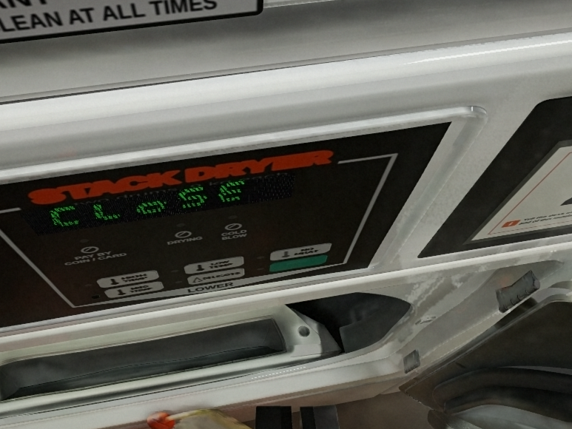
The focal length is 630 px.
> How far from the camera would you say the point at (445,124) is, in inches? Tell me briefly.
Roughly 7.0 inches from the viewpoint.
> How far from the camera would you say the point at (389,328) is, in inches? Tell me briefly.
Roughly 25.5 inches from the viewpoint.
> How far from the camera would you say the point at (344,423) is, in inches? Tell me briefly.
Roughly 46.0 inches from the viewpoint.
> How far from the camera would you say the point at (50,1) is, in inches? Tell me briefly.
Roughly 4.1 inches from the viewpoint.
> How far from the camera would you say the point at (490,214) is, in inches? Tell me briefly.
Roughly 10.2 inches from the viewpoint.
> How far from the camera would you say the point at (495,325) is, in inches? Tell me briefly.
Roughly 17.8 inches from the viewpoint.
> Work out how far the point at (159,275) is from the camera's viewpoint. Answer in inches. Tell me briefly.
Roughly 9.9 inches.
